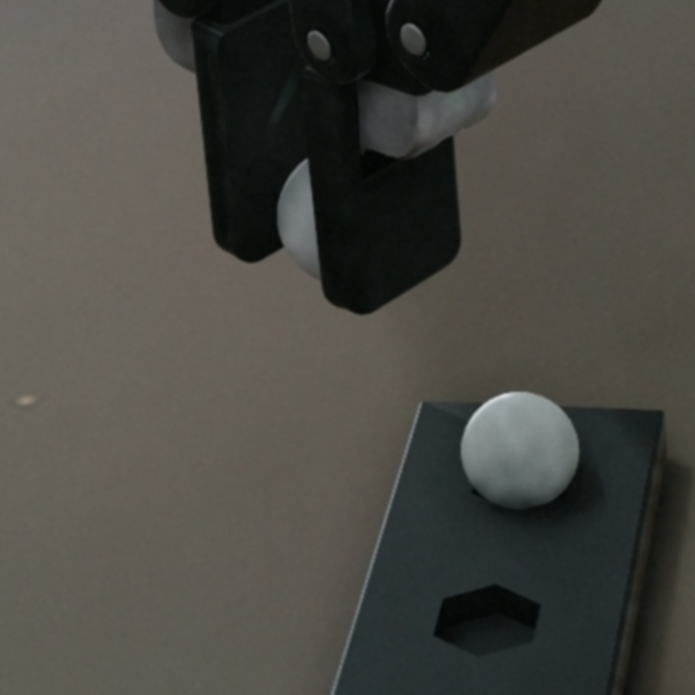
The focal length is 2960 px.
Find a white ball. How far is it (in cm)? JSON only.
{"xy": [533, 441], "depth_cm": 49.4}
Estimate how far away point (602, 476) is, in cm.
50.5
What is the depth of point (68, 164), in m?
0.640
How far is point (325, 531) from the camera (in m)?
0.518
